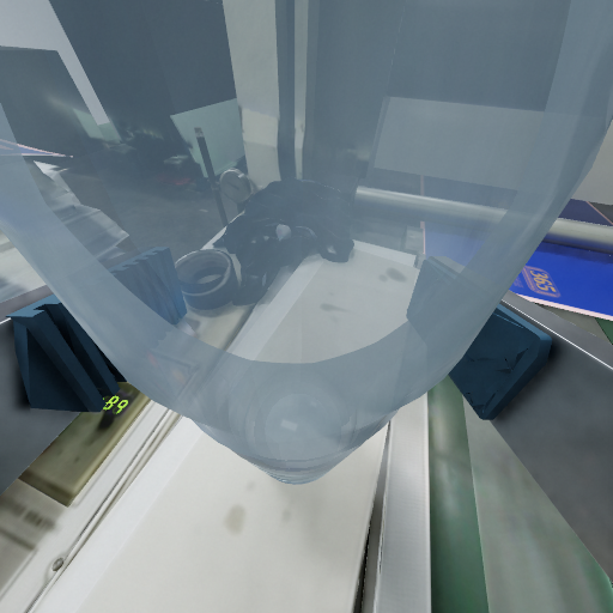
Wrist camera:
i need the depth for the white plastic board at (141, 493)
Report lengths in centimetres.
17.9 cm
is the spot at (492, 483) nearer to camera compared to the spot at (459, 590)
no
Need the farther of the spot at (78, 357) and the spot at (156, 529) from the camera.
the spot at (156, 529)
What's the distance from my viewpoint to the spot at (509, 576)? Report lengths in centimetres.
17.9 cm
